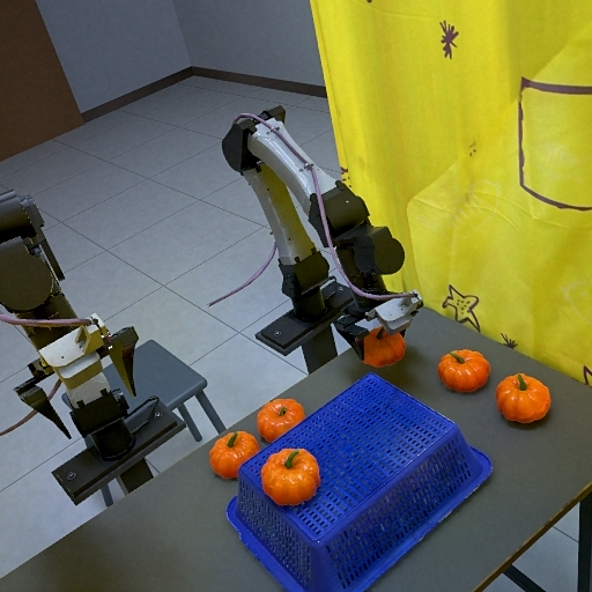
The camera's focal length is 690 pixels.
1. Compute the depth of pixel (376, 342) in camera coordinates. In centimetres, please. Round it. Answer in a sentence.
Pixel (376, 342) sits about 119 cm away.
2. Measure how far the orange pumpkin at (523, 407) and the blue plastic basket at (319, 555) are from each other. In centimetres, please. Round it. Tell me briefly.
approx 39 cm
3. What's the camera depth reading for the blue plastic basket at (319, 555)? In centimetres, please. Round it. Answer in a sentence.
It's 87 cm away.
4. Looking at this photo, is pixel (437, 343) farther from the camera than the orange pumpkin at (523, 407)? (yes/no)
Yes.
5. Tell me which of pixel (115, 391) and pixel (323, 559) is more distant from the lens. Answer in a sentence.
I'd go with pixel (115, 391).
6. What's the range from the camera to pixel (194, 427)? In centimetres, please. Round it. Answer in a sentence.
It's 222 cm away.
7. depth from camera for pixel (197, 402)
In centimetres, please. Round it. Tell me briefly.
Maybe 243 cm.
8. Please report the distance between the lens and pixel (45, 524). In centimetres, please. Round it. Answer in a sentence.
Its depth is about 211 cm.
